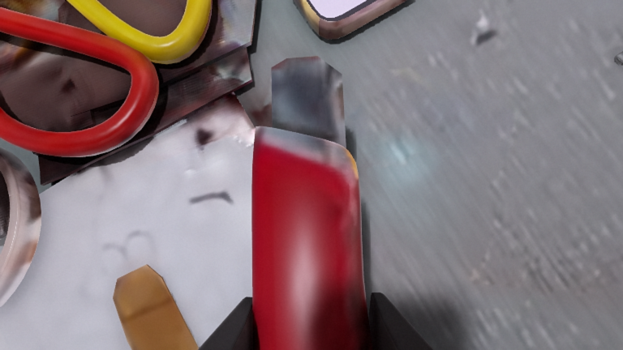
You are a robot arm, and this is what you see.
Let me know the depth of the large scissors seen at x=138, y=47. (Unit: inches) Leave out the unit. 6.4
Which object lies further away from the lens, the red utility knife seen at x=324, y=188 or the round container seen at x=20, y=236? round container
How far away from the viewer does the spot at x=23, y=206 sit, in inches? Leave out the unit. 6.2
Give me the range from the camera to the spot at x=435, y=168. (Unit: inches) Leave out the unit. 6.4
Need depth of the spot at x=319, y=173 from the camera. (Unit: inches) Leave out the unit. 4.3
what depth is the spot at x=445, y=281 at
(Unit: inches) Leave out the unit. 6.1
Please give distance of the large scissors seen at x=138, y=47 from the round container seen at x=20, y=236. (Unit: inches) Leave out the unit. 3.4
